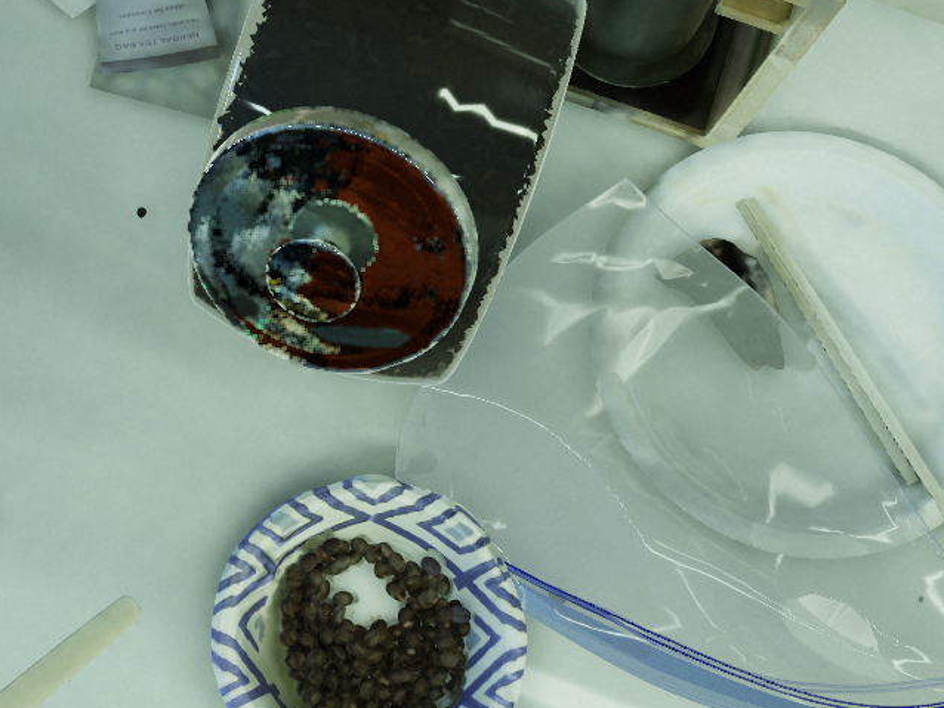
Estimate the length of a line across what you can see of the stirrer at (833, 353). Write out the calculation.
Real size: about 17.1 cm
Edge pixels: (740, 201), (912, 482)
Size in the image = sqrt((912 - 740)^2 + (482 - 201)^2) = 329 px
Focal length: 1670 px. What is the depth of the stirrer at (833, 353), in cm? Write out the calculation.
Distance from the camera = focal length * real size / size in the image = 1670 * 17.1 / 329 = 86.8 cm
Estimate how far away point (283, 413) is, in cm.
87.1
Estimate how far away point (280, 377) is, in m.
0.876
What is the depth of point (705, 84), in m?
0.909
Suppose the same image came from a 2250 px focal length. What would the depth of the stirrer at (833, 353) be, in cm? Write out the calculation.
Distance from the camera = focal length * real size / size in the image = 2250 * 17.1 / 329 = 116.9 cm
